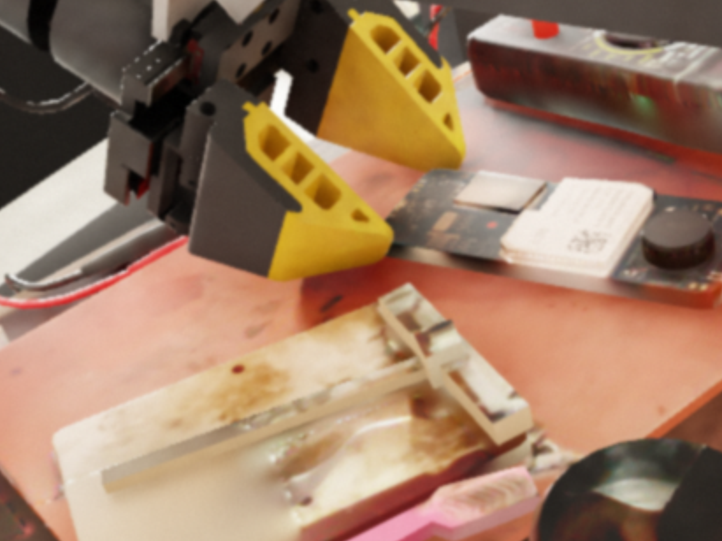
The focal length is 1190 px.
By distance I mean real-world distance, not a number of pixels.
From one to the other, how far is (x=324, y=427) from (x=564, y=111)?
6.75 inches

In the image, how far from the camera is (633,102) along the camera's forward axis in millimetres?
417

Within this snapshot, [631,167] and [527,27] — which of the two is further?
[527,27]

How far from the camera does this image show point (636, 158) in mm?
420

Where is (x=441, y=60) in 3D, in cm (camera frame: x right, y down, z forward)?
(2.9, -7.6, 43.6)

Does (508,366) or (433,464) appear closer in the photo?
(433,464)

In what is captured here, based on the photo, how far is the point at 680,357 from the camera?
337mm

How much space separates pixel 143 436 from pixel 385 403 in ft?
0.243

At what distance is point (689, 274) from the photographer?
354mm

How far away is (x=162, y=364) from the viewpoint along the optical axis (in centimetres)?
39.0

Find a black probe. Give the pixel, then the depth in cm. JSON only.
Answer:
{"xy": [106, 260], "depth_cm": 47.9}

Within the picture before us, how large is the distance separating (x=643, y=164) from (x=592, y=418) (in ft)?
0.406

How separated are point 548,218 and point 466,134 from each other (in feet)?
0.277

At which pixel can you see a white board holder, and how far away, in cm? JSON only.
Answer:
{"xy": [375, 373], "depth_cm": 34.5}

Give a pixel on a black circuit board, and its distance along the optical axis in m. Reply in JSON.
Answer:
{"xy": [628, 243], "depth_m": 0.373}

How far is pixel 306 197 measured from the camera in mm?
381

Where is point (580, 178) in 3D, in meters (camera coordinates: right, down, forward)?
(0.076, -0.032, 0.419)

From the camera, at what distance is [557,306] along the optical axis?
0.367 metres

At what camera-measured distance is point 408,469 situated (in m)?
0.319

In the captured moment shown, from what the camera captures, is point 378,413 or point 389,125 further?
point 389,125
